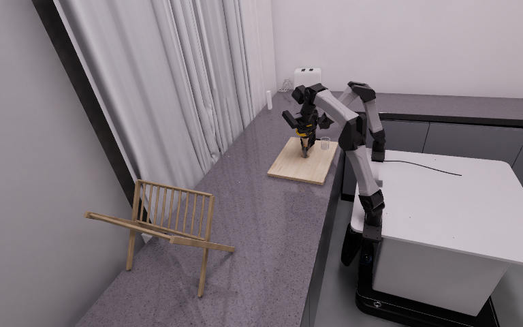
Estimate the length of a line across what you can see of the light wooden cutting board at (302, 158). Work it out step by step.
Actual size ≈ 27.6 cm
Edges: (279, 154), (330, 163)
Apparent size = √((330 − 279)² + (163 − 154)²) = 52 px
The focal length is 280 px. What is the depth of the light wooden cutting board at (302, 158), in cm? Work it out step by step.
Depth = focal length × actual size / apparent size = 280 × 27.6 / 52 = 148.6 cm
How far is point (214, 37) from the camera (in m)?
1.366
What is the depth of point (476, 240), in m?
1.060
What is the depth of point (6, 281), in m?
0.763
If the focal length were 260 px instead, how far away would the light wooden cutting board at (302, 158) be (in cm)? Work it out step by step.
Depth = focal length × actual size / apparent size = 260 × 27.6 / 52 = 138.0 cm
